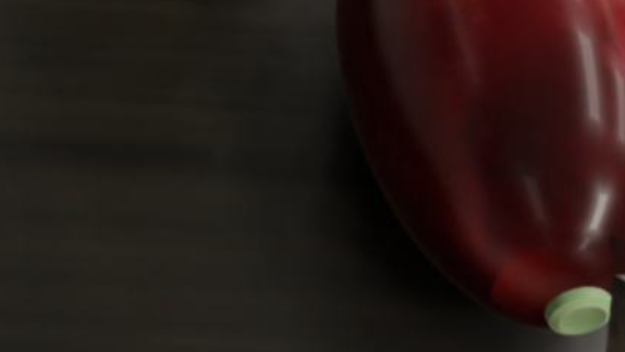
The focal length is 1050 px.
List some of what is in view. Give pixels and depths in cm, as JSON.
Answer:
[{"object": "dark red mango", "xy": [440, 2], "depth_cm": 19.8}]

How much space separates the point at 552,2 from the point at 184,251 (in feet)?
0.297

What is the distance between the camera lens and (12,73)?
25.4cm

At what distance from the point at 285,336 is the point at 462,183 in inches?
2.00

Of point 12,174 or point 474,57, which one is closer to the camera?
point 474,57

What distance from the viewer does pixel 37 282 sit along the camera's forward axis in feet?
0.701

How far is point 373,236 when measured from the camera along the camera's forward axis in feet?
0.755

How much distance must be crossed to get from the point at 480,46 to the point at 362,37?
1.16 inches

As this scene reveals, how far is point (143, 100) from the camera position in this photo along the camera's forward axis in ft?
0.826

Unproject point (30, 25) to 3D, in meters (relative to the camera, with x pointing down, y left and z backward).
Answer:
(-0.039, 0.072, -0.266)

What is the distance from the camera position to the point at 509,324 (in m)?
0.218

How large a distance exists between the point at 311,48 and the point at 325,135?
31mm

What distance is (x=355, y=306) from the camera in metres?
0.217

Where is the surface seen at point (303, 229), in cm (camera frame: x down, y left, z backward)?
(1.2, 0.2, -23.0)

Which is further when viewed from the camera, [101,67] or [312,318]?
[101,67]

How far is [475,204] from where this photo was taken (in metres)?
0.185

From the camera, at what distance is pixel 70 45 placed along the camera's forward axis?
0.861 ft
